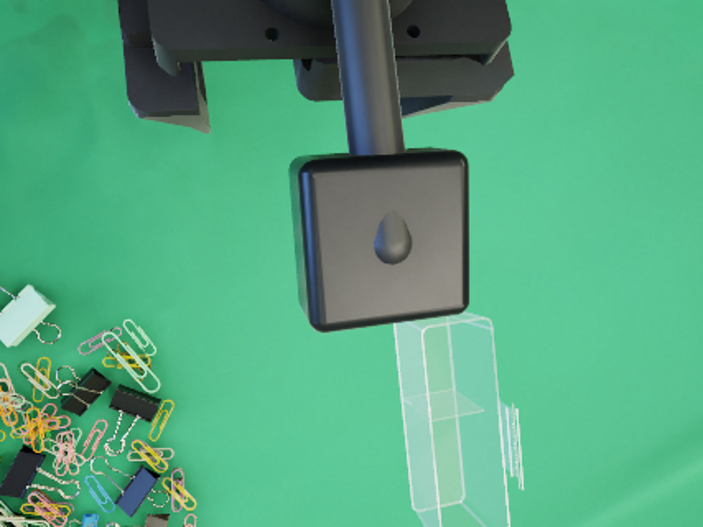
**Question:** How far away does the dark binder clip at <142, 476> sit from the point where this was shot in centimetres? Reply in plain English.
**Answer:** I'd estimate 37.4 centimeters.

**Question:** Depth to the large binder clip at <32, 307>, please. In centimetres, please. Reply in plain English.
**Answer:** 35.1 centimeters.

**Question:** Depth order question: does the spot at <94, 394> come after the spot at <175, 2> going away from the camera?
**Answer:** Yes.

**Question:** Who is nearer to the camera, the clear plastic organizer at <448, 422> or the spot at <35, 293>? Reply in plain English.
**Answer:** Going with the spot at <35, 293>.

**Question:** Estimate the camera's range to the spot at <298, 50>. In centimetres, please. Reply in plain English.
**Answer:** Maybe 16.3 centimeters.

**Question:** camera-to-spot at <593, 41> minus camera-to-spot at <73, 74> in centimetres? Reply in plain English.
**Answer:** 7.5 centimeters behind.

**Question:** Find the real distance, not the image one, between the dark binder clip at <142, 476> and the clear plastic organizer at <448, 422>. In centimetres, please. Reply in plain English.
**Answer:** approx 20.7 centimeters

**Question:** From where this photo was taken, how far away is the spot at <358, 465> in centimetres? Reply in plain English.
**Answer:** 41.5 centimeters.

